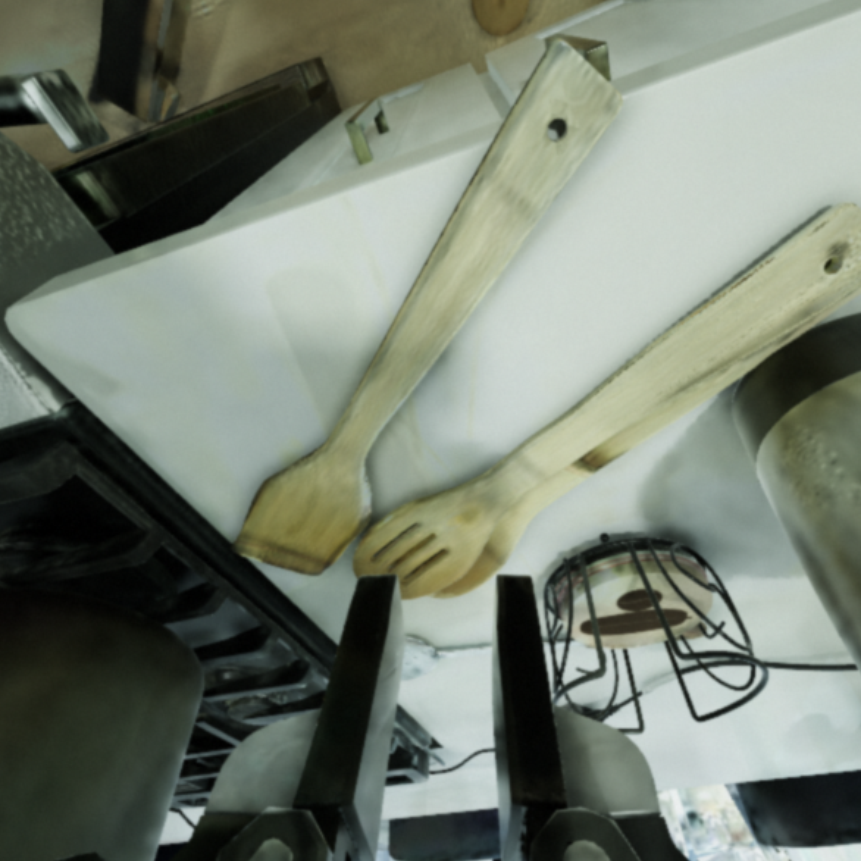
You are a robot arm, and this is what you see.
Q: In this wrist-cam shot, is the wooden utensils at (761, 321) on the left or the right side of the fingers? Use a full sentence.
A: In this image, the wooden utensils at (761, 321) sit on the gripper's right.
Q: Does reaching the wooden spatula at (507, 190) mean moving the hand left or right? Use a full sentence.
A: With the gripper as reference, the wooden spatula sits to the right.
Q: Along the tool's pointing axis, how far past the tip is the dark panel at (118, 190)? Use a full sentence.
A: In the pointing direction, the distance still to close between the jaws and the dark panel at (118, 190) is 0.274 m.
Q: Which one is the hand closer to, the cast iron grate at (138, 545) or the wire holder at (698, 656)? Use a full sentence.
A: Given the cast iron grate at (138, 545) and the wire holder, the closer one to the gripper is the wire holder.
Q: How far do I need to slide sideways to line up with the dark panel at (118, 190)? Use a full sentence.
A: For the fingers to line up with the dark panel at (118, 190), the hand should shift 0.212 m left.
Q: need to line the fingers up with point (714, 437), which way, left or right? Use a full sentence.
A: Compared with the jaws, point (714, 437) is off to the right.
Q: Moving forward 0.29 m along where it's aimed, does the hand stay short of the wooden utensils at (761, 321)? True or false?
A: false
